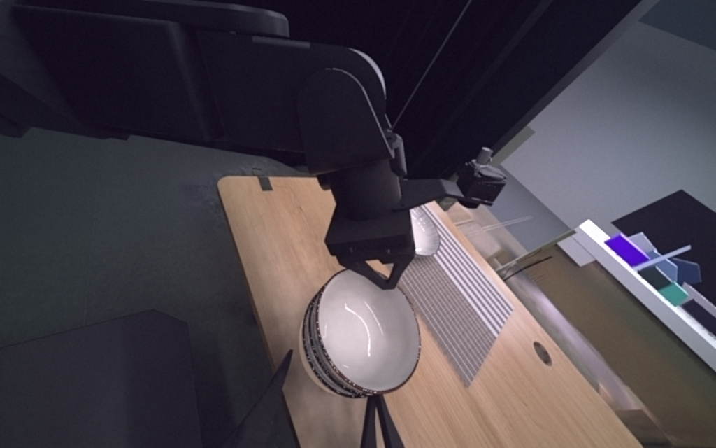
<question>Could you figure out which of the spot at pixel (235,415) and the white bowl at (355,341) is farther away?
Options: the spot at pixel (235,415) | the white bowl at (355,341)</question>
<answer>the spot at pixel (235,415)</answer>
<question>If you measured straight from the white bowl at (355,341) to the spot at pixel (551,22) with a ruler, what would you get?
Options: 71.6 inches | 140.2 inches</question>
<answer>71.6 inches</answer>
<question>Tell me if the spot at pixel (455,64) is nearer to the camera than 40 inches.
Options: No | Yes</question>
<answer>No</answer>
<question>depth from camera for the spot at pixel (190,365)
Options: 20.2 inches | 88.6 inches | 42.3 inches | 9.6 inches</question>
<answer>20.2 inches</answer>
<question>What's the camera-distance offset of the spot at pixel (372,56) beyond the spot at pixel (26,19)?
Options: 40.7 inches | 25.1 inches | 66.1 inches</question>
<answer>40.7 inches</answer>
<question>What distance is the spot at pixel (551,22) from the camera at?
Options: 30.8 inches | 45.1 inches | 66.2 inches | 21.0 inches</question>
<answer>45.1 inches</answer>
